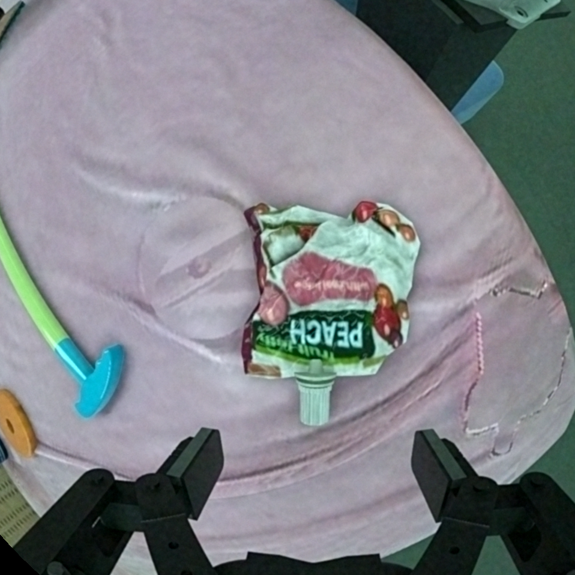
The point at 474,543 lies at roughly 3.7 centimetres from the camera.
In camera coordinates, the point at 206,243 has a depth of 17.5 centimetres.
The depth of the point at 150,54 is 17.2 centimetres.
